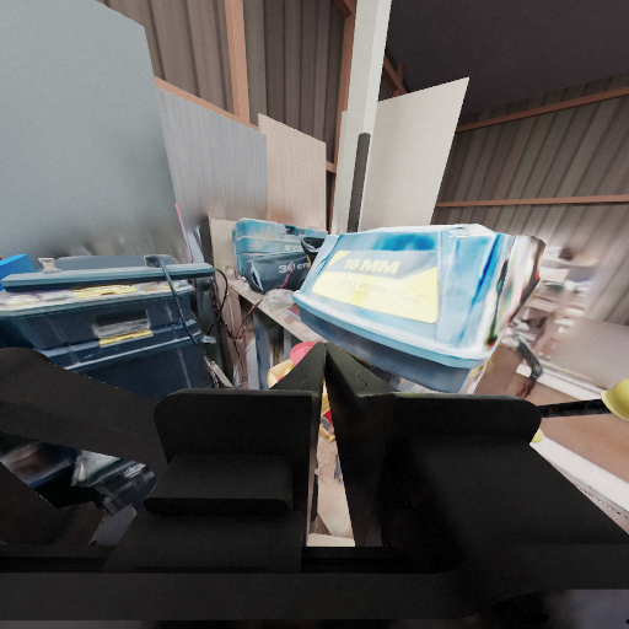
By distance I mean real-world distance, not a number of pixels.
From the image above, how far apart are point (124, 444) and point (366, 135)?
117.4 centimetres

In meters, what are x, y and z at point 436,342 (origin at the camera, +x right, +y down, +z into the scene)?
(0.069, 0.016, 0.108)

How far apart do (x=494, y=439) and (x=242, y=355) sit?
113.9 centimetres

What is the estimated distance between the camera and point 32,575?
0.022 meters

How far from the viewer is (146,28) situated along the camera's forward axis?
34.87 inches

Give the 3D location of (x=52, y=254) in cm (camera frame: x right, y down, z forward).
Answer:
(-91.3, -20.7, 66.0)

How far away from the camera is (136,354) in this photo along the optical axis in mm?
485

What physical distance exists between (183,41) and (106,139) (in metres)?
0.870

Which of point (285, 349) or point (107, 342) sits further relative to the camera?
point (285, 349)

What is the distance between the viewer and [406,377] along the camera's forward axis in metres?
0.126

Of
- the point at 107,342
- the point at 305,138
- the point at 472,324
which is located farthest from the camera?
the point at 305,138

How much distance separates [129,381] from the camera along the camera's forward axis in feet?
1.662

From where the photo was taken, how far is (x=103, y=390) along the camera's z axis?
17.7cm

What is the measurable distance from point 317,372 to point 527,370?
612 millimetres

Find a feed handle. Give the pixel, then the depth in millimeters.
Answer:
(619,404), 108 millimeters

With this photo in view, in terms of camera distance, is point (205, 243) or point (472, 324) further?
point (205, 243)

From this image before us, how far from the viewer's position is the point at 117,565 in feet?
0.091

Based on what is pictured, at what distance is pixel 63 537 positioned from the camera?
0.724 ft
